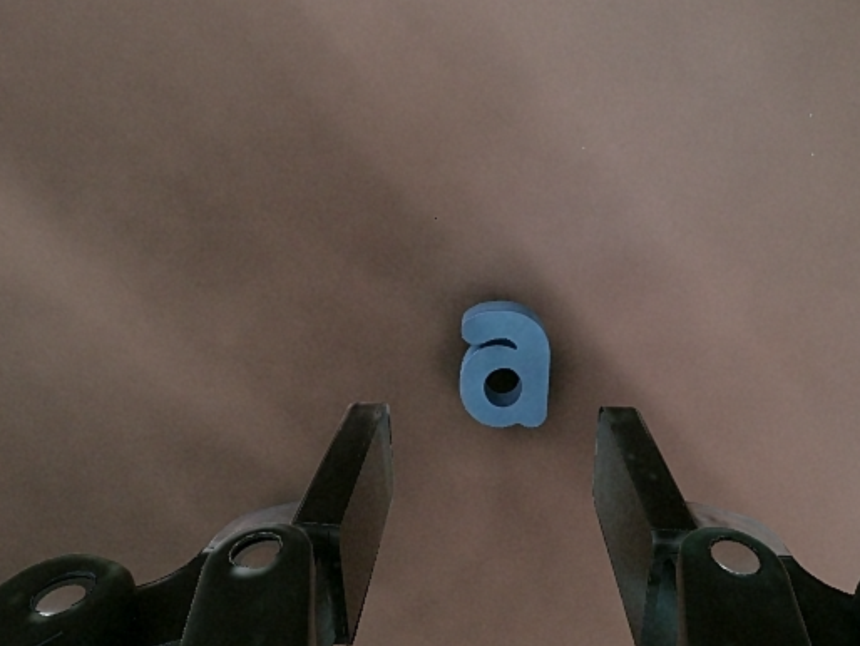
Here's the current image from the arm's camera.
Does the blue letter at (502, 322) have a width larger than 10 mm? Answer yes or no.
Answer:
yes
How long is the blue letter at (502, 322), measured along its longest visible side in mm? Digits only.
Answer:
34
